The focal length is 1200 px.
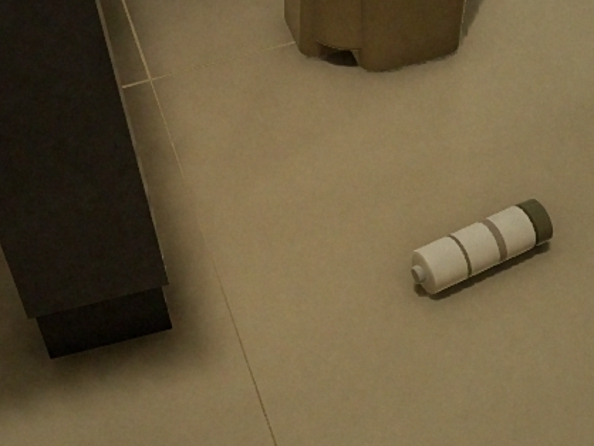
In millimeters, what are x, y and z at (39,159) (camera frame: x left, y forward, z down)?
(68, 312, -17)

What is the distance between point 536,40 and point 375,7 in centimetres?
6.5

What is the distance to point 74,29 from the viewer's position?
0.951ft

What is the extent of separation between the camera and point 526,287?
359 millimetres

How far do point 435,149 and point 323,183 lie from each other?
41 millimetres

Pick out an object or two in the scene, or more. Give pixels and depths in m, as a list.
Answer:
- battery (492, 237): 0.358 m

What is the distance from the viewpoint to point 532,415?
0.32 meters

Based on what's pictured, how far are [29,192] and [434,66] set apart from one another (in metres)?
0.19

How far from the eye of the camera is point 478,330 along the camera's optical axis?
1.145 ft

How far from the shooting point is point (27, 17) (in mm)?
285

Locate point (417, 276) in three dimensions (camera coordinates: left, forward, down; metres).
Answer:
(-0.035, 0.357, 0.016)

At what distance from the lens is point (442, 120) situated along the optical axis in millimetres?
425

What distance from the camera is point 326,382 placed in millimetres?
341

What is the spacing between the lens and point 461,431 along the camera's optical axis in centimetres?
32.3
